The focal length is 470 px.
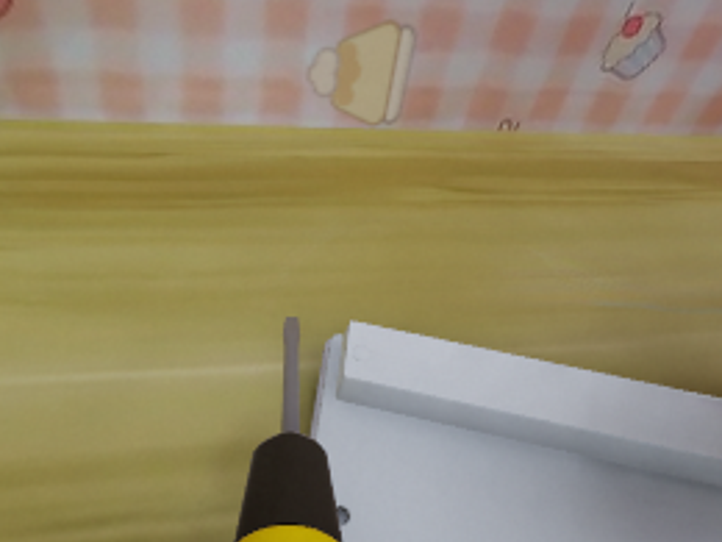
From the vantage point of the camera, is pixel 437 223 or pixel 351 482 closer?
pixel 351 482

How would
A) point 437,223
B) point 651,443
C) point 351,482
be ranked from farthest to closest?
point 437,223, point 651,443, point 351,482

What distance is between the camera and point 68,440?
5.27 inches

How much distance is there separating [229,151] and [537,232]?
0.17 m

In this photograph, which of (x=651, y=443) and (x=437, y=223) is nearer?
(x=651, y=443)

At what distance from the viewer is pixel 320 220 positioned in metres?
0.23

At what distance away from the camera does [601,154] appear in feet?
1.12

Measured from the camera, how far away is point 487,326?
0.20 metres

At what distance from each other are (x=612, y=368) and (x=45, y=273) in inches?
8.95

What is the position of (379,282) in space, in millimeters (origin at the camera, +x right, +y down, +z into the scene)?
(5, 3, 209)

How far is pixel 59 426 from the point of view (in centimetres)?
13.6

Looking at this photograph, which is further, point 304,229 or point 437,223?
point 437,223

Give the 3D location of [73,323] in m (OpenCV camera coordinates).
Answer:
(-0.107, 0.019, 0.160)

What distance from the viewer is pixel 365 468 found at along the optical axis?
0.14m

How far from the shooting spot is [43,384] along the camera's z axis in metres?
0.14

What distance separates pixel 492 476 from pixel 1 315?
0.17 meters

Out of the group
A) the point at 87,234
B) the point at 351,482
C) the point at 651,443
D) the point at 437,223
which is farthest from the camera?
the point at 437,223

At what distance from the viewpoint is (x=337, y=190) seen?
25.3 centimetres

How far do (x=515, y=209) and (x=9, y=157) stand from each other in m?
0.28

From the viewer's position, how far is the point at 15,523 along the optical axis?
0.12 metres

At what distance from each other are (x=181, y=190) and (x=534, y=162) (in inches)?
8.79

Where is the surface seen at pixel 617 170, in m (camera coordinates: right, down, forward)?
(0.162, -0.069, 0.328)

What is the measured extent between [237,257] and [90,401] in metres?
0.08
